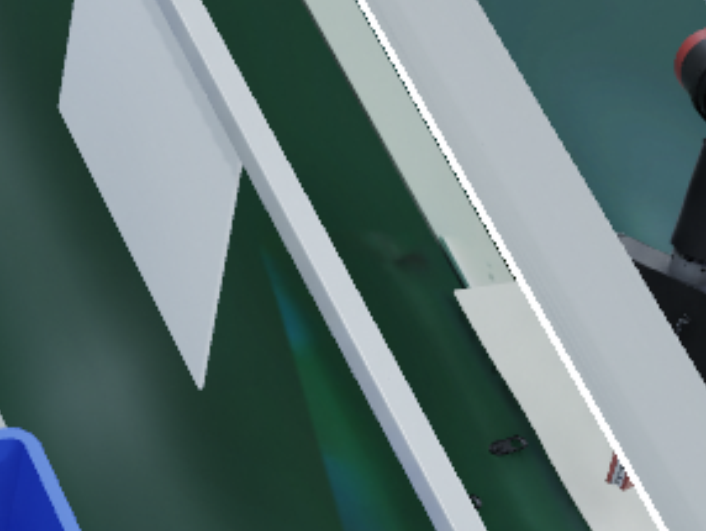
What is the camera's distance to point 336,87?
452.2 cm

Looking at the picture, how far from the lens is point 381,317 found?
169.67 inches

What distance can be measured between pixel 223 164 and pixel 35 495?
424 millimetres

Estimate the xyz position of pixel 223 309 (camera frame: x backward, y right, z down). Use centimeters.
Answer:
(-428.8, -9.9, 3.4)

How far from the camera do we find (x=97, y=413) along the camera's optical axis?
4175 mm

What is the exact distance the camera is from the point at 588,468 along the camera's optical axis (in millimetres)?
4203

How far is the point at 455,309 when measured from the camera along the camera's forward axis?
170.46 inches

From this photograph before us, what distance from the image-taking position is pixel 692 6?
4.672 meters

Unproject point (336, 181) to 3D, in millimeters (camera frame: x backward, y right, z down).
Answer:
(-4429, -13, -66)

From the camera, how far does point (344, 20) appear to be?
15.038 ft

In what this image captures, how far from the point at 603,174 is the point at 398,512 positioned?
45.5 centimetres

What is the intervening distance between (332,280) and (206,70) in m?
0.213

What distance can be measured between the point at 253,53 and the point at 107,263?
305mm

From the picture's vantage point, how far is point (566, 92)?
4.555 meters

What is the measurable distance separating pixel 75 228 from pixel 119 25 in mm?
623

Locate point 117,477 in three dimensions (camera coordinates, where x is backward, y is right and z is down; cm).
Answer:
(-412.4, -17.3, 15.6)

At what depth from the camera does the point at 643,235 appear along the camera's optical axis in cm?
442.7
